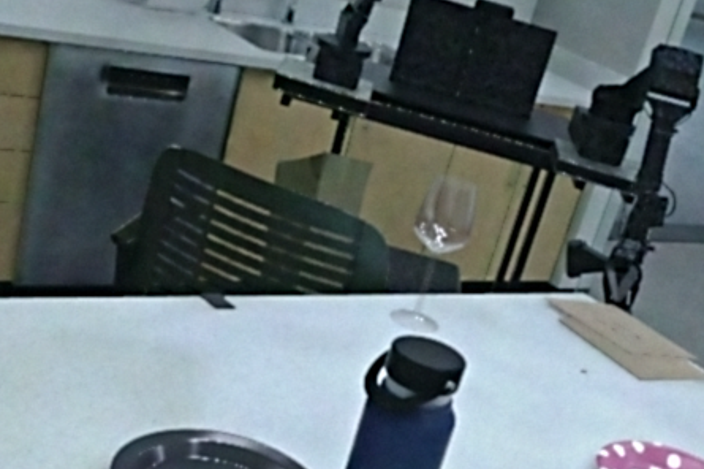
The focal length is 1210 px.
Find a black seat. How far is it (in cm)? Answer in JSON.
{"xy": [154, 219], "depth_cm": 206.9}
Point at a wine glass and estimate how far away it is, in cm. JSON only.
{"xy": [442, 225], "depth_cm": 173.2}
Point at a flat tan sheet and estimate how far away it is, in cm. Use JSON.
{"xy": [603, 316], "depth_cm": 208.3}
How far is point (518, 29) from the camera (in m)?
2.890
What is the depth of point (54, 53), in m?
3.246
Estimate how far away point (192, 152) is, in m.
1.982
